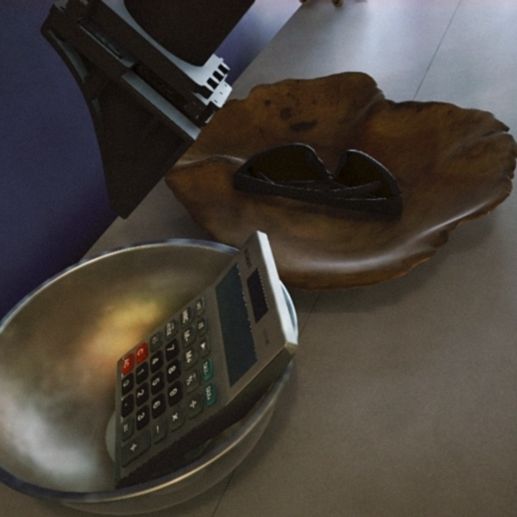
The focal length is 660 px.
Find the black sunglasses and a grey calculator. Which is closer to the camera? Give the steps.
Black sunglasses: at (384, 193), depth ≈ 51.9 cm
Grey calculator: at (170, 382), depth ≈ 38.6 cm
Compare the depths: 38.6 < 51.9
Closer: grey calculator
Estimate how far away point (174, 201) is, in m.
0.63
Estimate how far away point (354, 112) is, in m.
0.61
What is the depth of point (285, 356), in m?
0.32
